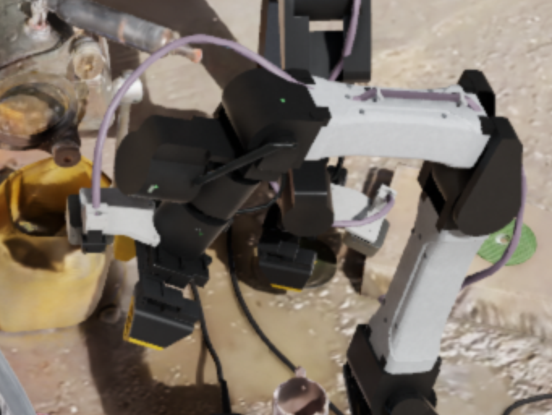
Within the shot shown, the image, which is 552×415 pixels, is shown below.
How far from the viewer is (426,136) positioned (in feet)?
11.566

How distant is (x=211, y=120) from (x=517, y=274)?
104.2 centimetres

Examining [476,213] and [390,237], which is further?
[390,237]

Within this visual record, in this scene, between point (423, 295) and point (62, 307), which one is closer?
point (423, 295)

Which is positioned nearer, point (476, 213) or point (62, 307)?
point (476, 213)

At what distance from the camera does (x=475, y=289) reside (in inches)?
174.95

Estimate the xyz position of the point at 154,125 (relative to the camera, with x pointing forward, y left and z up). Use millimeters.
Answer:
(3430, 105, 71)

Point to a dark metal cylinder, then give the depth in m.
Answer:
[18, 25], 3.850 m

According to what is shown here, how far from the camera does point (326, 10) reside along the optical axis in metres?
4.059

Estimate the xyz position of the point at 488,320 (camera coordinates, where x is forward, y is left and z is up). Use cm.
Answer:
(447.1, -23.9, -12.7)

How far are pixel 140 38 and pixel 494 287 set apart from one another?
31.62 inches

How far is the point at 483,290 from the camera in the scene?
14.575ft

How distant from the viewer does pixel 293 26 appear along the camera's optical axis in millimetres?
4055

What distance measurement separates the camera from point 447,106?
3536 mm

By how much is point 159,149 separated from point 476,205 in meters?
0.329

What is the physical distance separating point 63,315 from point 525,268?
521 millimetres

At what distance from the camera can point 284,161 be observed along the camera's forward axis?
3443 millimetres

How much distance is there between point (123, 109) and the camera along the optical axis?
404.3cm
